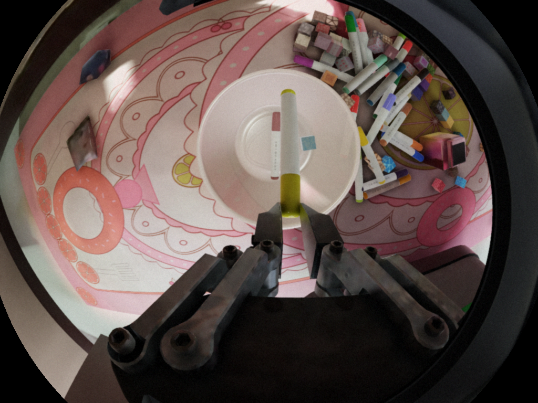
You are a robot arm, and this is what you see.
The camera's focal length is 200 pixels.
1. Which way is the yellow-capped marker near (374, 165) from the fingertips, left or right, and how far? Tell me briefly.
Something like 148 mm to the right.
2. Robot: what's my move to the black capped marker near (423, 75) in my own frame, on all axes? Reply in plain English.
To get to the black capped marker near (423, 75): 237 mm to the right, 172 mm up and 152 mm forward.
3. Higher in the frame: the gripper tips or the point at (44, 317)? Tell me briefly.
The gripper tips are higher in the frame.
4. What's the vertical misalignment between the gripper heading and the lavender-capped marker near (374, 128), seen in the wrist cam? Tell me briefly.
You need 62 mm up.
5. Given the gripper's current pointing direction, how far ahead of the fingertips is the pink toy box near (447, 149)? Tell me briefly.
124 mm more.
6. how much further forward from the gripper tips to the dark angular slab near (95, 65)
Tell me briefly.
Around 153 mm to go.
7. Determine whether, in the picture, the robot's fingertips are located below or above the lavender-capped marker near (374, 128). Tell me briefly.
The robot's fingertips appear below the lavender-capped marker near (374, 128) in the picture.
